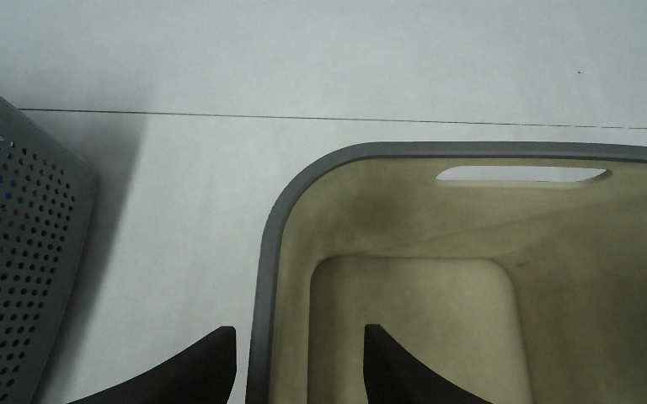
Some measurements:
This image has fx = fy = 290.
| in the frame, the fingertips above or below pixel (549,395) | above |
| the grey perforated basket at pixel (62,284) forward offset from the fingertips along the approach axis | 6.6 inches |
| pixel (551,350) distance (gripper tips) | 10.5 inches |
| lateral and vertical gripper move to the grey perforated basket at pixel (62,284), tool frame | left by 9.8 inches, then down by 1.6 inches |
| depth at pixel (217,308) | 12.0 inches |
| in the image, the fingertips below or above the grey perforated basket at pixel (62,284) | below |
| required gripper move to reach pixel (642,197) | right by 7.5 inches, then up by 2.2 inches, then forward by 2.1 inches |
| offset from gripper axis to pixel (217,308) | left by 4.0 inches, then down by 2.8 inches |
